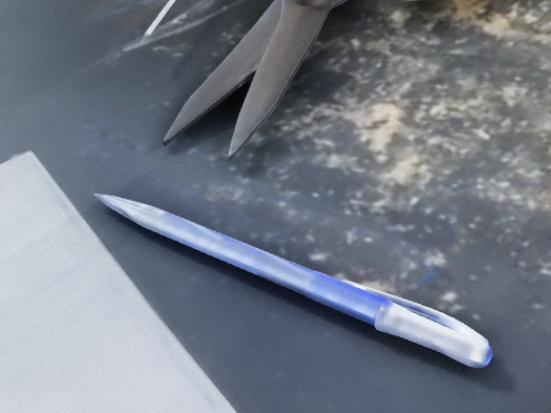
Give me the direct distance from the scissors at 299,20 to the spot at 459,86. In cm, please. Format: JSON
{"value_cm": 6.5}

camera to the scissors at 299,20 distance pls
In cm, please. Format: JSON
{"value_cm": 39.8}

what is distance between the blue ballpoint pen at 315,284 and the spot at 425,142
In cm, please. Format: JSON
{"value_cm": 8.5}

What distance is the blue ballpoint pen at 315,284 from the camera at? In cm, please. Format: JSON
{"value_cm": 31.6}

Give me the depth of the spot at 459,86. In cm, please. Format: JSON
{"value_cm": 39.3}

